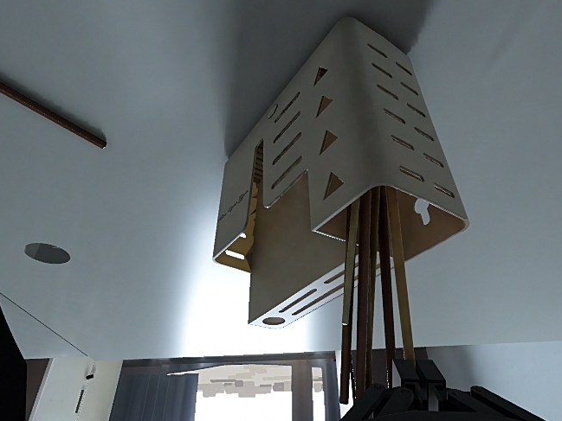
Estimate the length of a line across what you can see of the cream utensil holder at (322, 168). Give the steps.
Physical size ≈ 20.3 cm
Opposite edges: (216, 225), (428, 111)
Apparent size = √((428 - 216)² + (225 - 111)²) = 241 px
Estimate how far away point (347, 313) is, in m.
0.205
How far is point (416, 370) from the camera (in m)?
0.182
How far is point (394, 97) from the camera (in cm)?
26.3
